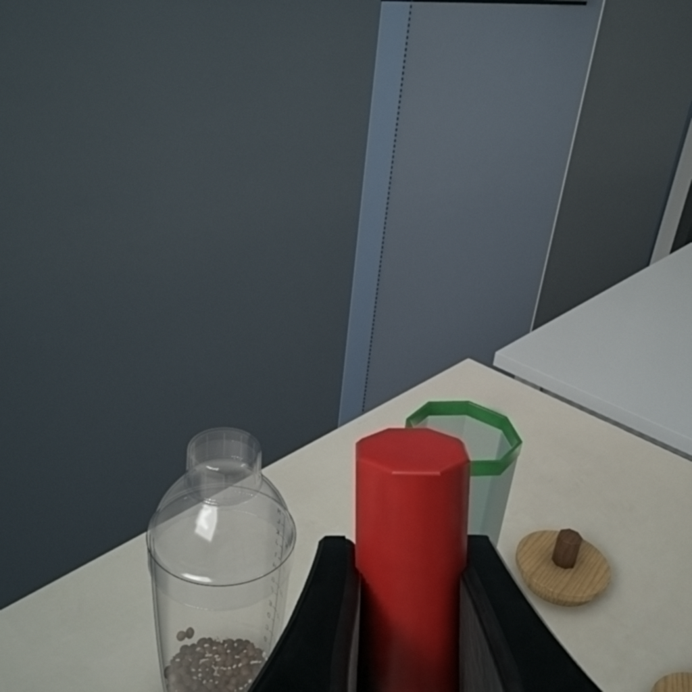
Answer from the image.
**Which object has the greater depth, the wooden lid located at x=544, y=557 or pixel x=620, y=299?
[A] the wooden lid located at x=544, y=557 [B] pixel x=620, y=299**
B

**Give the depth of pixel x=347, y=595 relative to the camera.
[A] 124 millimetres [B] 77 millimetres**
A

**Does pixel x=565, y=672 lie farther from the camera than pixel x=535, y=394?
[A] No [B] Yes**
A

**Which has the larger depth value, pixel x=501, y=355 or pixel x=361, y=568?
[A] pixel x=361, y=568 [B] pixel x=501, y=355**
B

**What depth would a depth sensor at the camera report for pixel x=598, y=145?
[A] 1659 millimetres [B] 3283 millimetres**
A

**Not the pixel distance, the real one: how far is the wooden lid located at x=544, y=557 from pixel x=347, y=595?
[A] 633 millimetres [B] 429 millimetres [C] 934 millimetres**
A

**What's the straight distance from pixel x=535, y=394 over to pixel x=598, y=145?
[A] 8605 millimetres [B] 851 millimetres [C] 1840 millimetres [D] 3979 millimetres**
B

